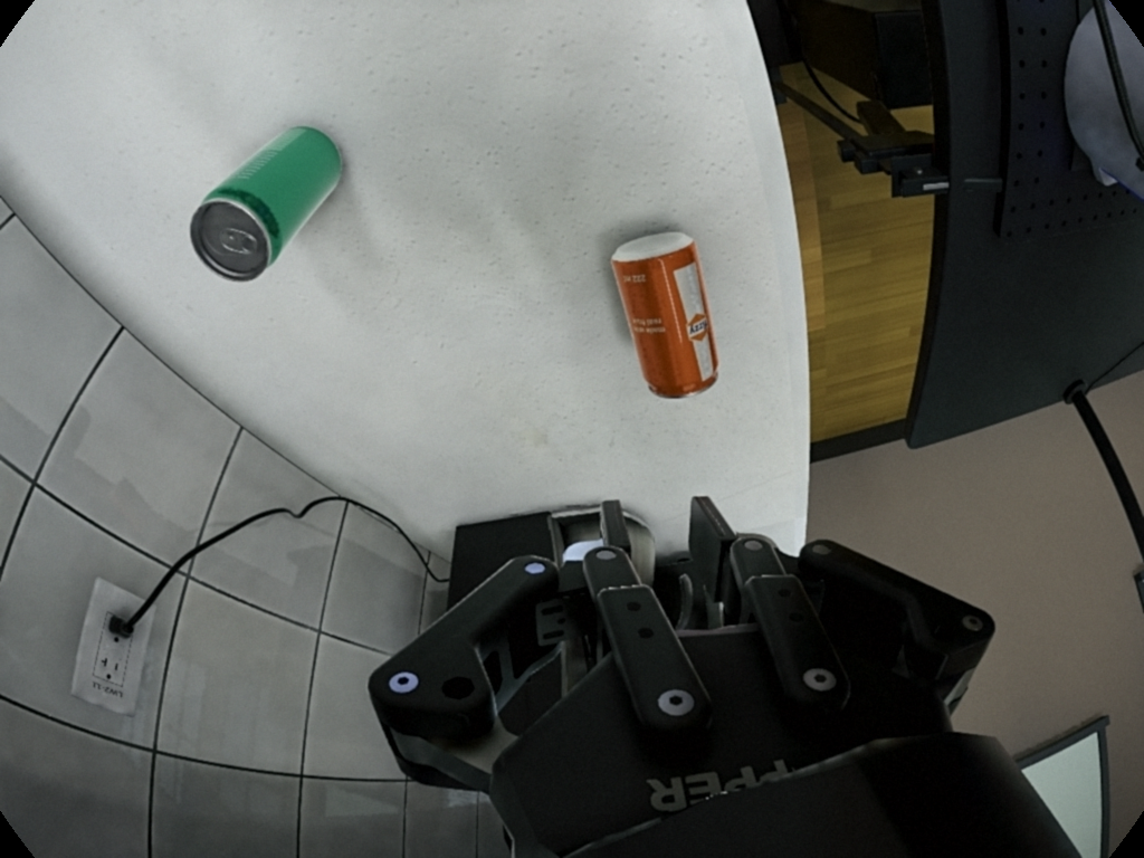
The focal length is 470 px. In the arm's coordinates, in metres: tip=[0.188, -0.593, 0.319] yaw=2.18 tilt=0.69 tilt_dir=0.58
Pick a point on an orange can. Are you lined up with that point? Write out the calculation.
Orange can: at (682, 313)
Going straight down, the gripper lands at: (617, 213)
Gap right in the picture: about 0.038 m
Gap up in the picture: about -0.035 m
Picture right, in the arm's axes = (cos(yaw), sin(yaw)) = (cos(2.18), sin(2.18)) = (-0.572, 0.820)
Picture up, in the arm's axes = (-sin(yaw), cos(yaw)) = (-0.820, -0.572)
Move = gap right * picture right + gap up * picture up = 0.038 * (-0.572, 0.820) + (-0.035) * (-0.820, -0.572) = (0.007, 0.051) m
Goal = tip + move = (0.188, -0.593) + (0.007, 0.051) = (0.195, -0.542) m
Length of the move = sqrt(0.007^2 + 0.051^2) = 0.051 m
Lined up (within 0.02 m)? 0.051 >= 0.02, so no
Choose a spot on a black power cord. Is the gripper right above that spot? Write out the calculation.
Black power cord: at (170, 573)
Going straight down, the gripper lands at: (617, 213)
Gap right in the picture: about -0.407 m
Gap up in the picture: about -0.167 m
Picture right, in the arm's axes = (cos(yaw), sin(yaw)) = (cos(2.18), sin(2.18)) = (-0.572, 0.820)
Picture up, in the arm's axes = (-sin(yaw), cos(yaw)) = (-0.820, -0.572)
Move = gap right * picture right + gap up * picture up = -0.407 * (-0.572, 0.820) + (-0.167) * (-0.820, -0.572) = (0.370, -0.238) m
Goal = tip + move = (0.188, -0.593) + (0.370, -0.238) = (0.558, -0.831) m
Length of the move = sqrt(0.370^2 + (-0.238)^2) = 0.440 m
Lined up (within 0.02 m)? 0.440 >= 0.02, so no
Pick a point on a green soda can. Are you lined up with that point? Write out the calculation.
Green soda can: at (270, 187)
Going straight down, the gripper lands at: (617, 213)
Gap right in the picture: about -0.185 m
Gap up in the picture: about 0.081 m
Picture right, in the arm's axes = (cos(yaw), sin(yaw)) = (cos(2.18), sin(2.18)) = (-0.572, 0.820)
Picture up, in the arm's axes = (-sin(yaw), cos(yaw)) = (-0.820, -0.572)
Move = gap right * picture right + gap up * picture up = -0.185 * (-0.572, 0.820) + 0.081 * (-0.820, -0.572) = (0.039, -0.198) m
Goal = tip + move = (0.188, -0.593) + (0.039, -0.198) = (0.227, -0.791) m
Length of the move = sqrt(0.039^2 + (-0.198)^2) = 0.202 m
Lined up (within 0.02 m)? 0.202 >= 0.02, so no
